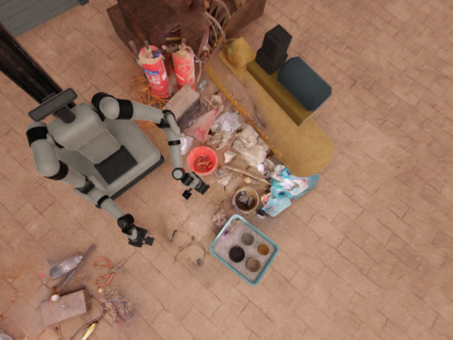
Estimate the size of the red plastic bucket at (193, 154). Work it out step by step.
True size ≈ 19.0 cm
Edges: (186, 163), (217, 158)
Size in pixels = √((217 - 186)² + (163 - 158)²) = 31 px
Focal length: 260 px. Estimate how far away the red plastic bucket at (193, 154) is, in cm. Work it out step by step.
Distance = focal length × true size / size in pixels = 260 × 19.0 / 31 = 159.4 cm
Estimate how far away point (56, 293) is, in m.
1.363
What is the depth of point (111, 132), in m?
1.528
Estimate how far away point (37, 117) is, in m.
0.937
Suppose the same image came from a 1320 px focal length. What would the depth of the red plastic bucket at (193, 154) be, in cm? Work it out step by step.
Distance = focal length × true size / size in pixels = 1320 × 19.0 / 31 = 809.0 cm
